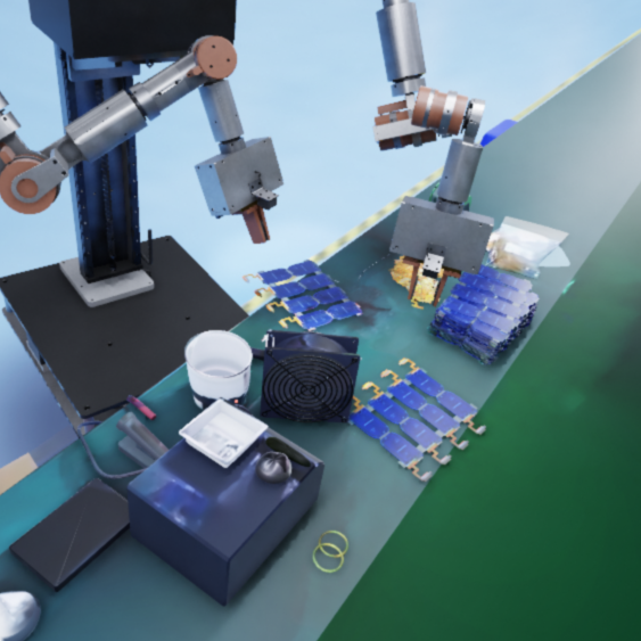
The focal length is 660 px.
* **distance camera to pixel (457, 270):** 1039 mm
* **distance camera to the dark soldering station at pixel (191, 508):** 660 mm
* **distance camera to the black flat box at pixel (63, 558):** 684 mm
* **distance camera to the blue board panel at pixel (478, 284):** 1103 mm
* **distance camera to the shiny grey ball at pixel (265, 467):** 691 mm
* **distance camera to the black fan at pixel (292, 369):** 833 mm
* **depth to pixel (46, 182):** 826 mm
